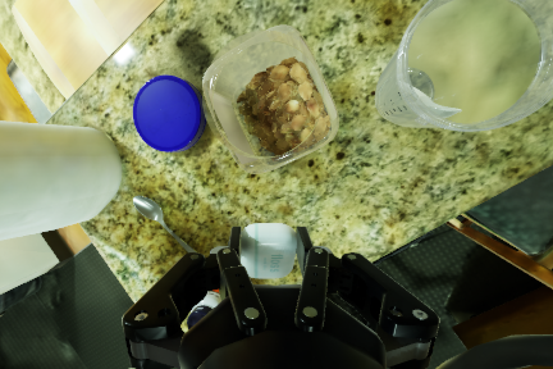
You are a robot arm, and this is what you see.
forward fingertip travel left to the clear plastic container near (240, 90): 0.233 meters
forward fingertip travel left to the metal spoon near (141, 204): 0.236 meters
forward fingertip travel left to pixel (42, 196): 0.122 meters
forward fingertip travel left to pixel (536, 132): 0.148 meters
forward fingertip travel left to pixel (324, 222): 0.179 meters
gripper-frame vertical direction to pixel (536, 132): up
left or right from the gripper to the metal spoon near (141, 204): left
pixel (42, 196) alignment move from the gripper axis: left 0.266 meters, down 0.014 meters
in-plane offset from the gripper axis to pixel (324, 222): right 0.094 meters, down 0.076 meters
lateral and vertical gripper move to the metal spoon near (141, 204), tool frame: left 0.197 meters, down 0.071 meters
